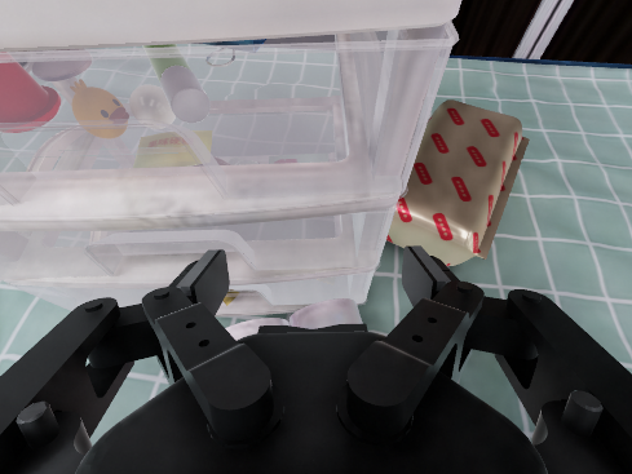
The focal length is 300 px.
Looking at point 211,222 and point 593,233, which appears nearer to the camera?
point 211,222

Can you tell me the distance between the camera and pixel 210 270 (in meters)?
0.123

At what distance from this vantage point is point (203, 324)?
0.076 meters

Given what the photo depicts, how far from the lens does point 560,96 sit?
34.4cm

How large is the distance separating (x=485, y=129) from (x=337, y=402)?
0.877 feet

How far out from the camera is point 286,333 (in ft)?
0.268

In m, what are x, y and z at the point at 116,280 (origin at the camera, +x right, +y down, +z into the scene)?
(-0.109, 0.024, 0.165)

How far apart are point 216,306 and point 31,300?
0.669 ft

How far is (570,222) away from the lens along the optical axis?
25.4 cm

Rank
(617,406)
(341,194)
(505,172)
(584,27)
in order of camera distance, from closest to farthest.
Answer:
(617,406), (341,194), (505,172), (584,27)

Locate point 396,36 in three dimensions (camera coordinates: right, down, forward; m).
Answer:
(0.021, -0.052, 0.077)

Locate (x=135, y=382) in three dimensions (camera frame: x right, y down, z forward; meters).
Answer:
(-0.120, 0.097, 0.199)

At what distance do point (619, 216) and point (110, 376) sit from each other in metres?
0.371

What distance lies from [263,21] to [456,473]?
0.294 feet

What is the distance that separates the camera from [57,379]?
70mm

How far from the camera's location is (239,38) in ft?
0.207

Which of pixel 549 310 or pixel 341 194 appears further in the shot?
pixel 341 194

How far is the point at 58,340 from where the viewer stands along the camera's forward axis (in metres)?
0.080

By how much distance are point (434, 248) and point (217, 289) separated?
6.29 inches

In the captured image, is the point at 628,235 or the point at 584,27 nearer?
the point at 628,235

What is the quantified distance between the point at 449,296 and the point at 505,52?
622mm

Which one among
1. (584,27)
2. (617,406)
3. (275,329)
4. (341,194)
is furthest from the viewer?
(584,27)

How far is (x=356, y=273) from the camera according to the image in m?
0.171
